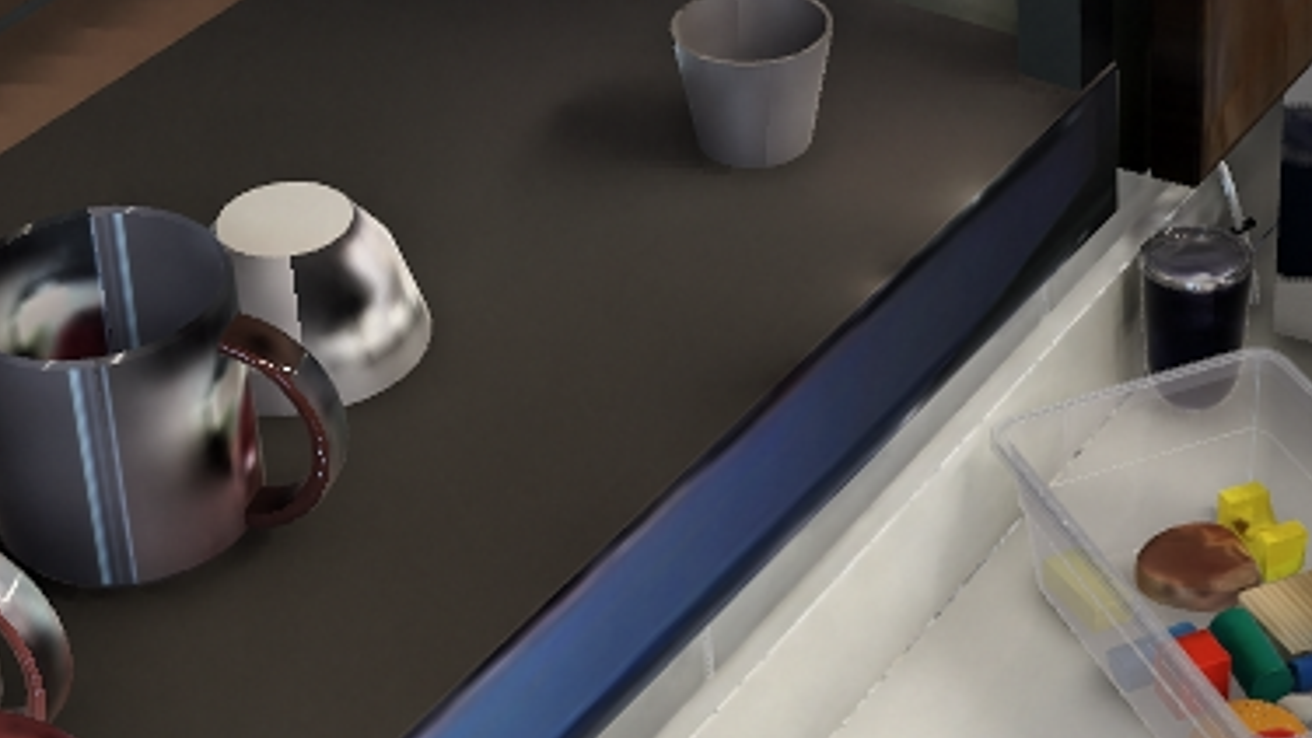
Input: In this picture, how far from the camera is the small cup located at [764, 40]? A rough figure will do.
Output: about 101 centimeters
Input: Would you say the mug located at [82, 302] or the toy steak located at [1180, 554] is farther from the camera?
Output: the toy steak
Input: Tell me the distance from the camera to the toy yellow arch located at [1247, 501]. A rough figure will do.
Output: about 179 centimeters
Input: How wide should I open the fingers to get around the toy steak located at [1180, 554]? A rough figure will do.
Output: about 7 centimeters
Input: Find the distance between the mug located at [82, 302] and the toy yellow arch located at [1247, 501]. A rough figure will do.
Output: about 113 centimeters
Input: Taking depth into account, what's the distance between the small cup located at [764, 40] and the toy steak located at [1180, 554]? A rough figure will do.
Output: about 88 centimeters
